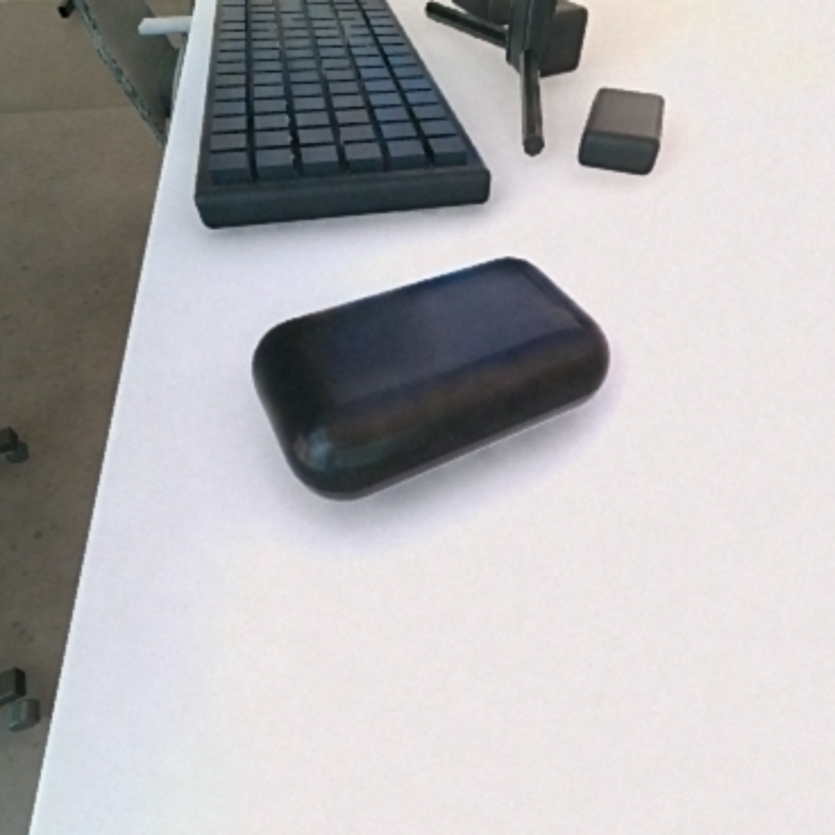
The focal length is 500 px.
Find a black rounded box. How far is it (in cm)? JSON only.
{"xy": [334, 386], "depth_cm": 12.1}
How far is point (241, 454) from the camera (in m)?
0.15
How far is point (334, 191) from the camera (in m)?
0.21
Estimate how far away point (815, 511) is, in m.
0.14
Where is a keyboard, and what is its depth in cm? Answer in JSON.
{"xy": [325, 64], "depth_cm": 28.1}
